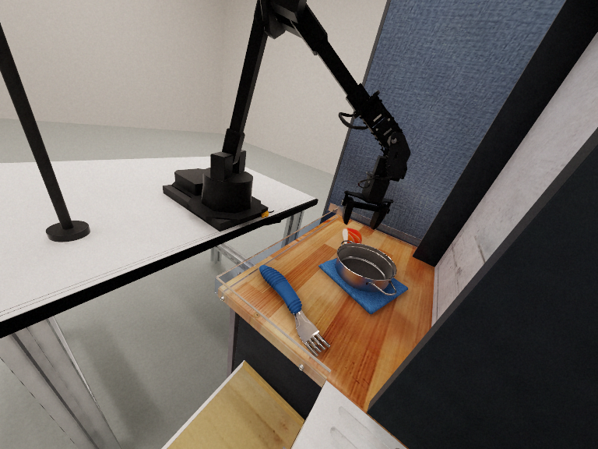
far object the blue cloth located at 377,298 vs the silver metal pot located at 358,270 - The silver metal pot.
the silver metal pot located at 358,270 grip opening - 9.6 centimetres.
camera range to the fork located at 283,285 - 28.4 centimetres.
